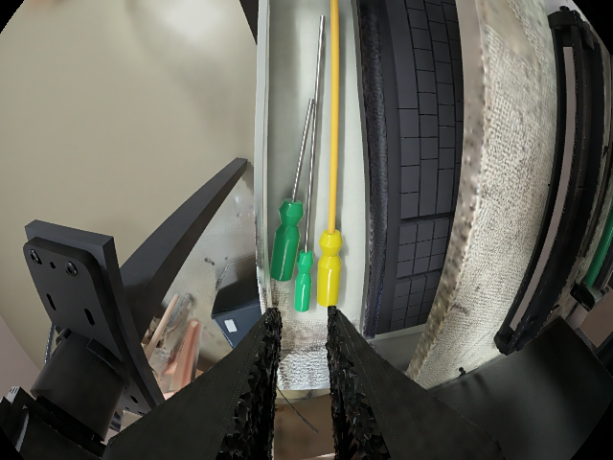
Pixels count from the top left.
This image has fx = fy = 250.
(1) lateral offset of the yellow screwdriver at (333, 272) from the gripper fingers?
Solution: Close to 0.028 metres to the right.
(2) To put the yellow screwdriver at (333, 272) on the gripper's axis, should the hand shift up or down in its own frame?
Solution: It's down.
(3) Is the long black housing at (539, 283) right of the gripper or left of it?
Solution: Right!
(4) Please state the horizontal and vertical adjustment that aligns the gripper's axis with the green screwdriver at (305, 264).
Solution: The alignment correction needed for the green screwdriver at (305, 264) in the end effector's frame is 0.001 metres to the right and 0.056 metres down.
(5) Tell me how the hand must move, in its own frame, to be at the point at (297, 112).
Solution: The hand-frame displacement from the fingertips to the point at (297, 112) is 0.005 metres to the left, 0.078 metres up and 0.142 metres forward.
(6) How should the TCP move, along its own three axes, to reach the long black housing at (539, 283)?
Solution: Move the gripper 0.169 metres to the right, 0.014 metres down and 0.021 metres forward.
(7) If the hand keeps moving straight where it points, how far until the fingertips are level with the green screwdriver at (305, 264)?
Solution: I'd say 0.124 metres.
